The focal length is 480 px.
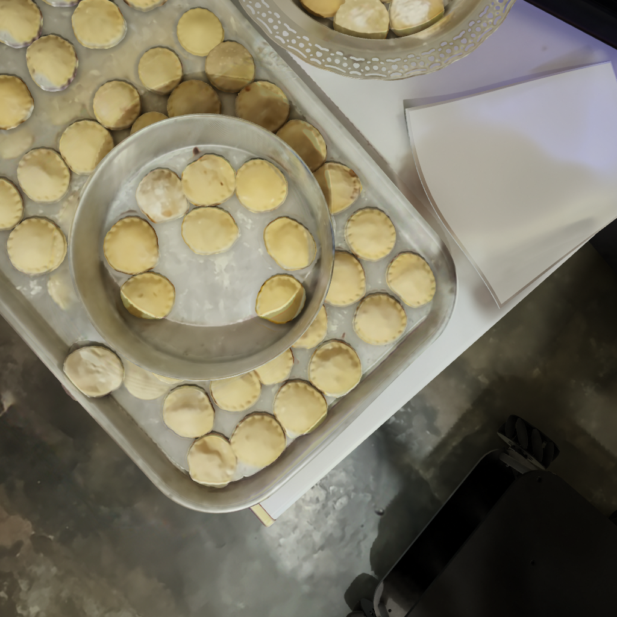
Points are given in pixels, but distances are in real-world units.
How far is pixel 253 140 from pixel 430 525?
1084 millimetres

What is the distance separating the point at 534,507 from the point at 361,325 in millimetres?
804

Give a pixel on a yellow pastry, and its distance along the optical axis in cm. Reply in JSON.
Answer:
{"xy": [203, 236], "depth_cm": 48.8}

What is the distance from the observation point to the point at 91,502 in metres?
1.28

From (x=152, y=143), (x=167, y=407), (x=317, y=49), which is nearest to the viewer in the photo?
(x=317, y=49)

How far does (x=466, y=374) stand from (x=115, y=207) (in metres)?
1.12

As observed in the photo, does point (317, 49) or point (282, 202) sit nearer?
point (317, 49)

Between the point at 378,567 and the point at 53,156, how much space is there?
1.29 m

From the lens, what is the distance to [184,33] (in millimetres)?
510

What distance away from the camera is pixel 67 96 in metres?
0.51

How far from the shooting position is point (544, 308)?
4.501ft

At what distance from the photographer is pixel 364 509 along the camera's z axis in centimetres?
132.8

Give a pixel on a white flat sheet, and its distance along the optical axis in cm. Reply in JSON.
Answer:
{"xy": [502, 153], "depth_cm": 53.1}

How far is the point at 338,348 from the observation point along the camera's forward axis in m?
0.52

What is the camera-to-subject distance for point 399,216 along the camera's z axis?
1.696 feet

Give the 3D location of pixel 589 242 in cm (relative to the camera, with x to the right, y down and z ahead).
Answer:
(81.9, -19.2, 138.4)

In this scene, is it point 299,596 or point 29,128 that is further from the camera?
point 299,596

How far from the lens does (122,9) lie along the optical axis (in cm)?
51.3

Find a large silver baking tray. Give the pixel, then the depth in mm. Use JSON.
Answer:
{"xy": [50, 319], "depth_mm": 502}

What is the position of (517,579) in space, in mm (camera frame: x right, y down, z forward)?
(456, 592, 1039)

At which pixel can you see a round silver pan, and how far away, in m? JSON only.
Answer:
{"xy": [214, 320], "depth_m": 0.500}
